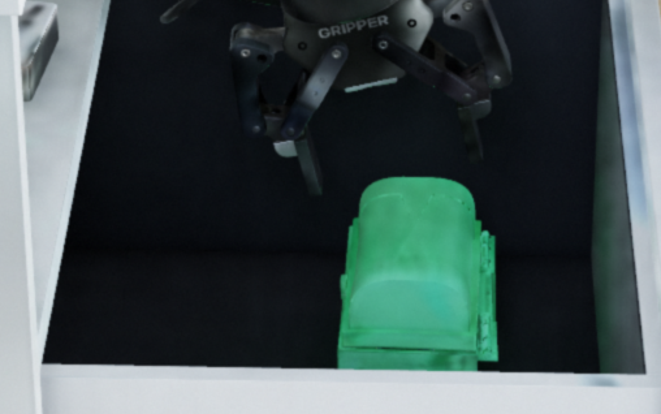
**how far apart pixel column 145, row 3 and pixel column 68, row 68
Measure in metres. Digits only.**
0.2

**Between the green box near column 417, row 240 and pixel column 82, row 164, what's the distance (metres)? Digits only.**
0.3

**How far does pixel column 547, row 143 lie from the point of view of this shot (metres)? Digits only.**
2.1

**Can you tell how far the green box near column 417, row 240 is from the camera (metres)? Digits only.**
1.9

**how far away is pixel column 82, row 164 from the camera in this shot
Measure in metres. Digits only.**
2.1

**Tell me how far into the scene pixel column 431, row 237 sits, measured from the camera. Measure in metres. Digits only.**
1.9

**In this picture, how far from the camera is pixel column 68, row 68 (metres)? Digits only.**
1.8

